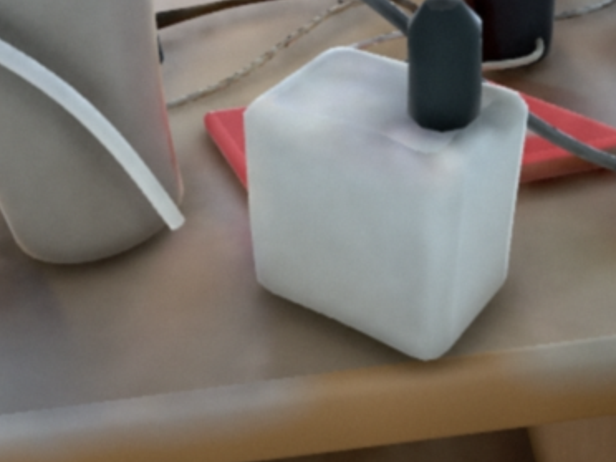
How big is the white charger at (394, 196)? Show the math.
Physical size ≈ 7.3 cm
Opposite edges: (318, 55), (465, 327)
Size in the image = √((465 - 318)² + (327 - 55)²) = 309 px
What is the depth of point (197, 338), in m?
0.215
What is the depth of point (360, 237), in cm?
18.7
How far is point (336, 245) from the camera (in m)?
0.194
